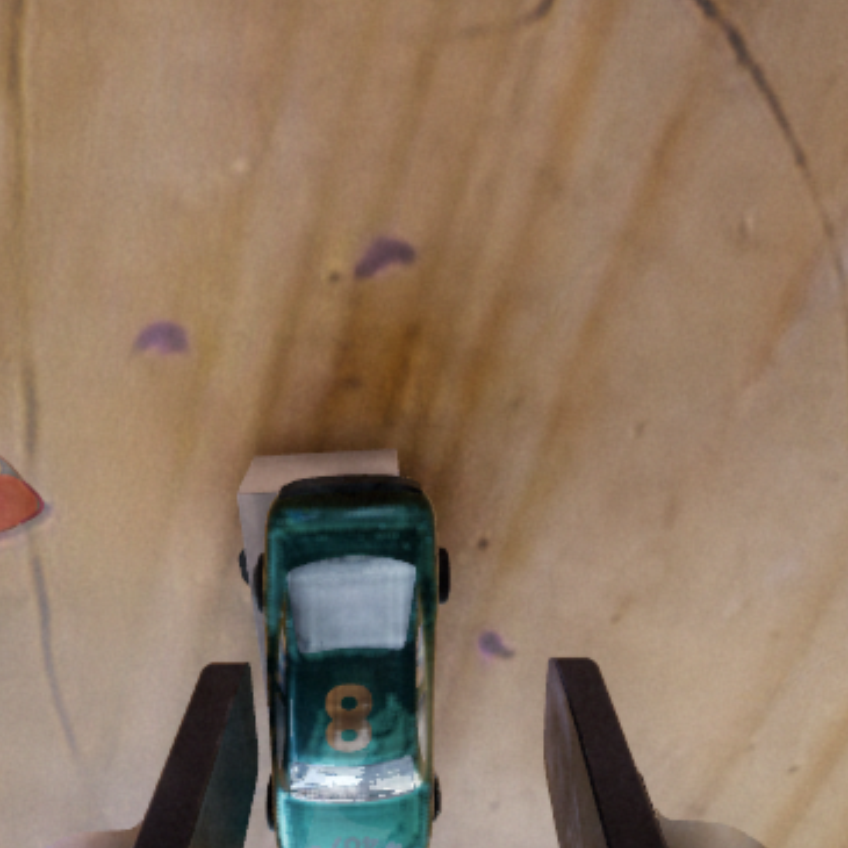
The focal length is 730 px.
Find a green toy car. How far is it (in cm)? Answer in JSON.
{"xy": [347, 686], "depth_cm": 9.9}
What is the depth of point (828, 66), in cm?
10.7
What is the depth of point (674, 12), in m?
0.10
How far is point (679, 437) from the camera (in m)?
0.13
